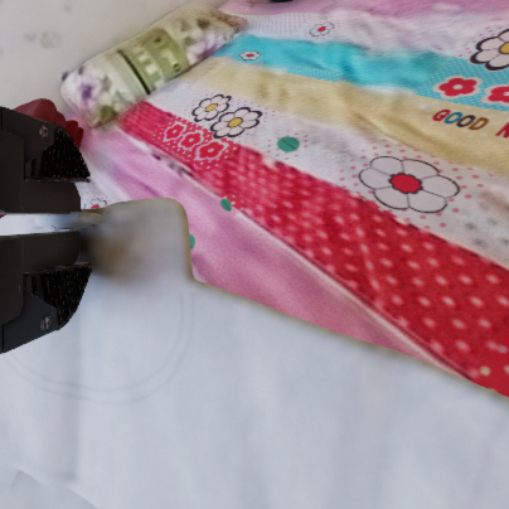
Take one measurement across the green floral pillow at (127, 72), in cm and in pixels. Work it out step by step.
Real size: about 48.5 cm
Edges: (72, 109), (222, 12)
Size in pixels = sqrt((222 - 72)^2 + (109 - 12)^2) = 179 px
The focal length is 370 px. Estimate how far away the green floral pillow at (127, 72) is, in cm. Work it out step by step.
Depth = focal length * real size / size in pixels = 370 * 48.5 / 179 = 100.3 cm
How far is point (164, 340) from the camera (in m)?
0.156
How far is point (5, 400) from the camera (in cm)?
21.1
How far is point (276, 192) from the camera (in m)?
0.494
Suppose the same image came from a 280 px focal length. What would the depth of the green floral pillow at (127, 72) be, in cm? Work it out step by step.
Depth = focal length * real size / size in pixels = 280 * 48.5 / 179 = 75.9 cm
